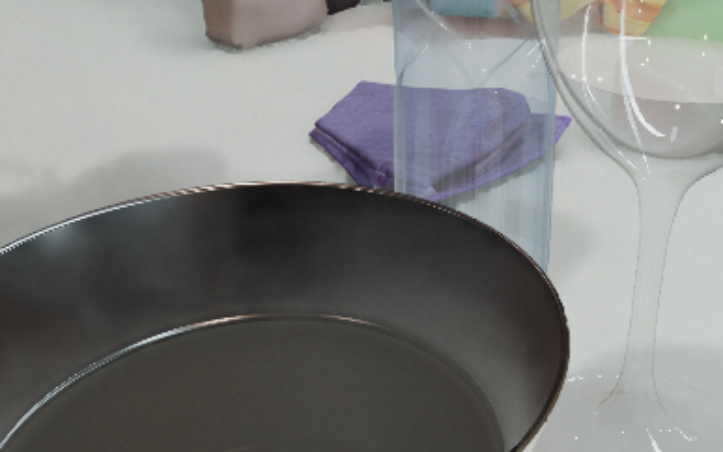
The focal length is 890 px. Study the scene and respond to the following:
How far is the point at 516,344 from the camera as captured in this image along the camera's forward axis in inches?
2.52

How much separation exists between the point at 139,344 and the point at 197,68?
618 mm

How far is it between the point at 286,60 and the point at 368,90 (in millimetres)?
140

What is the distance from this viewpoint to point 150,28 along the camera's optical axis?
789mm

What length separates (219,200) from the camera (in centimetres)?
7.8

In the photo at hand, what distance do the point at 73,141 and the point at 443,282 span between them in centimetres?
49.7

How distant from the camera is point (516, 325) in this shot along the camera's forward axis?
64 millimetres

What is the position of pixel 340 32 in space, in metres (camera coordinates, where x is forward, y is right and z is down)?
(0.766, -0.017, -0.166)

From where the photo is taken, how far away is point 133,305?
0.076 meters

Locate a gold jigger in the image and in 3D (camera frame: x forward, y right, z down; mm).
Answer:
(281,415), at (69, -6, 14)

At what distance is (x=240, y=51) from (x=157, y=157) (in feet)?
0.758

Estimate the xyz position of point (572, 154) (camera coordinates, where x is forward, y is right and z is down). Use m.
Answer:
(0.495, 0.120, -0.041)

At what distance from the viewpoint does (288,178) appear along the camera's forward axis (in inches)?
18.71

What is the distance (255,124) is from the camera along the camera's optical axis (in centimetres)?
55.5

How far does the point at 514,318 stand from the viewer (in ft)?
0.213
